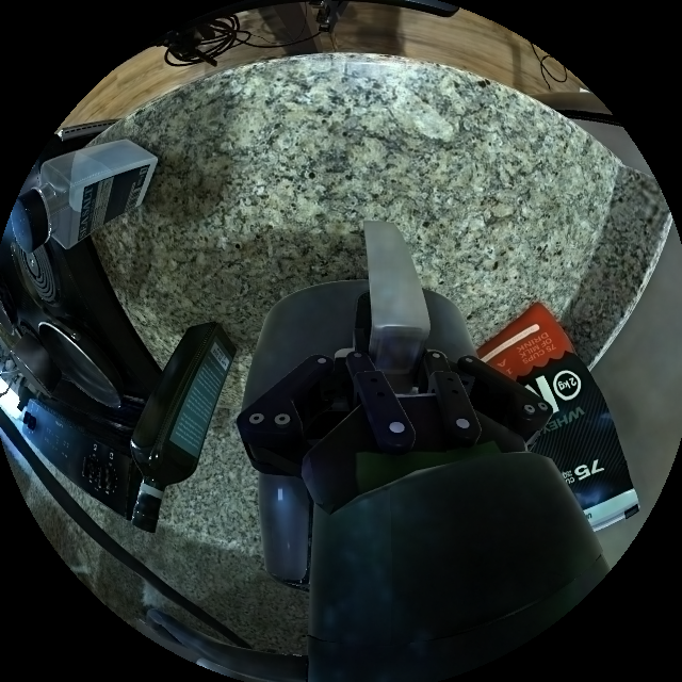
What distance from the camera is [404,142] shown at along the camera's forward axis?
0.573 feet

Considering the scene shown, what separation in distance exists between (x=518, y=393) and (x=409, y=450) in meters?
0.065

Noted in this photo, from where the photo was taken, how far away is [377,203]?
22.3 centimetres

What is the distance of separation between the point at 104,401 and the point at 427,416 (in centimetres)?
70.9

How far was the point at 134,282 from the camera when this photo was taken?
0.937ft

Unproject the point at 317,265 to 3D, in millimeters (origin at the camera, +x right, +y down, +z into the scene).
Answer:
(-28, -89, 278)

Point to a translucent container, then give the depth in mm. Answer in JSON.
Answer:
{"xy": [115, 182], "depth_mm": 126}

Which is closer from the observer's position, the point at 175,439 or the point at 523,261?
the point at 175,439

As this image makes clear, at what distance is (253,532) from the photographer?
1.106ft

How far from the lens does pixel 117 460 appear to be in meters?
0.308

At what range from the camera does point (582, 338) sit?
0.255 metres

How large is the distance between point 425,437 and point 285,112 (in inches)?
10.78

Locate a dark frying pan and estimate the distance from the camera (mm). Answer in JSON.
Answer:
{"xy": [83, 366], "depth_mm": 357}

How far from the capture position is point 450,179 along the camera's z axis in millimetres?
196

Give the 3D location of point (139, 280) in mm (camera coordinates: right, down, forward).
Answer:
(-318, -95, 284)

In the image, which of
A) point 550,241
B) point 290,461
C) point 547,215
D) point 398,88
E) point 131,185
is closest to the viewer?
point 290,461

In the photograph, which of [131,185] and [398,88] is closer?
[398,88]

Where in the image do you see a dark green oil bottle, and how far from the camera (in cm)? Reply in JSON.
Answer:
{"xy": [207, 345], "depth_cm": 30.6}

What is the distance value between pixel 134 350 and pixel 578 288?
2.663ft

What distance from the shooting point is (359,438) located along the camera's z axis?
76 mm
